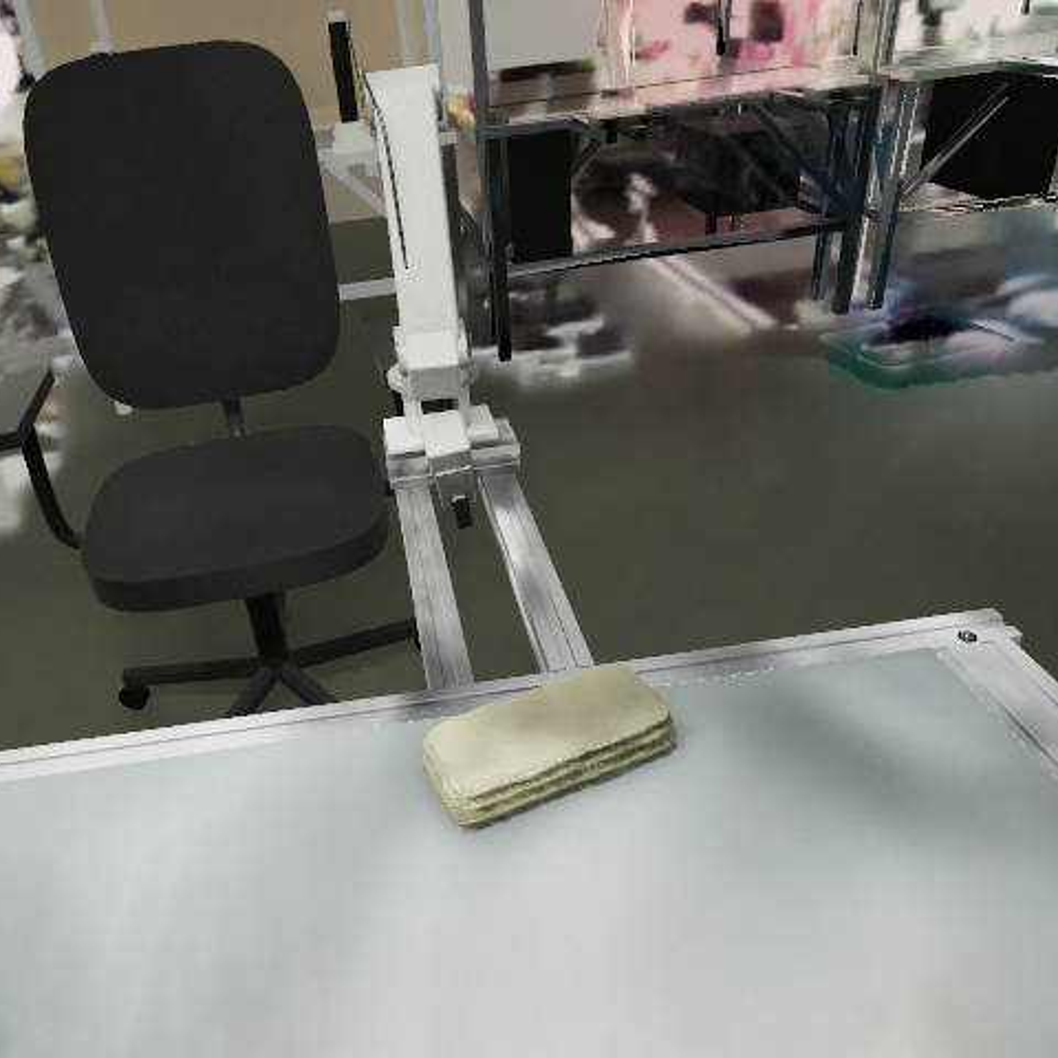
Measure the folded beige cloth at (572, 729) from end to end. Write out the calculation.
Actual size: about 13.8 cm
Opposite edges: (432, 784), (658, 696)
Size in pixels = sqrt((658 - 432)^2 + (784 - 696)^2) = 243 px
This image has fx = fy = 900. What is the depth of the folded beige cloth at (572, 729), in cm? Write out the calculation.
Distance = focal length * actual size / size in pixels = 900 * 13.8 / 243 = 51.1 cm
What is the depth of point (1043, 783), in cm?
46.7
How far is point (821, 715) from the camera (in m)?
0.525
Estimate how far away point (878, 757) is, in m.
0.494
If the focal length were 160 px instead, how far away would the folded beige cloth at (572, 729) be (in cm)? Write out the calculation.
Distance = focal length * actual size / size in pixels = 160 * 13.8 / 243 = 9.1 cm
